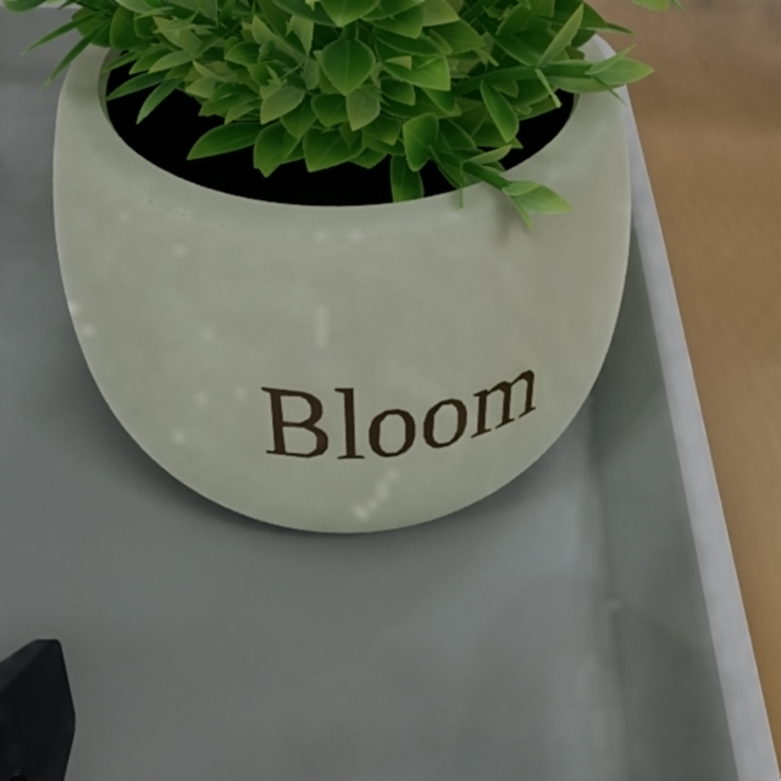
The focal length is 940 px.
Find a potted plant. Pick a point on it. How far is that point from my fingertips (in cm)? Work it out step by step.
Where the fingertips would meet: at (440, 668), depth ≈ 11.2 cm
Potted plant: at (222, 230), depth ≈ 14.3 cm
Forward = object depth − fingertip depth = 14.3 − 11.2 = 3.1 cm
Right of the fingertips ≈ -3.1 cm
Down from the fingertips ≈ -5.8 cm
Straight-line distance = √(forward² + right² + down²) = √(3.1² + (-3.1)² + (-5.8)²) = 7.3 cm
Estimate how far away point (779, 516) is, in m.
0.208
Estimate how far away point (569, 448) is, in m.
0.215
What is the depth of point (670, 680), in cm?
16.5
